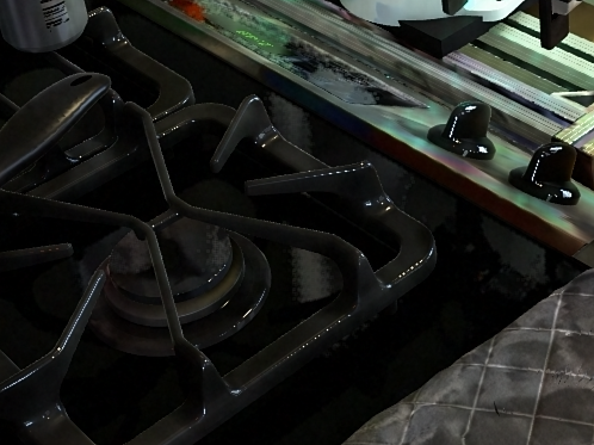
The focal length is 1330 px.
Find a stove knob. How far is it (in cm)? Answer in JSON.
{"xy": [472, 115], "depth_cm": 86.6}
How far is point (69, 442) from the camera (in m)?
0.633
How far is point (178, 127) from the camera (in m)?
0.848
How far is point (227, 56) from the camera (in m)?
0.956
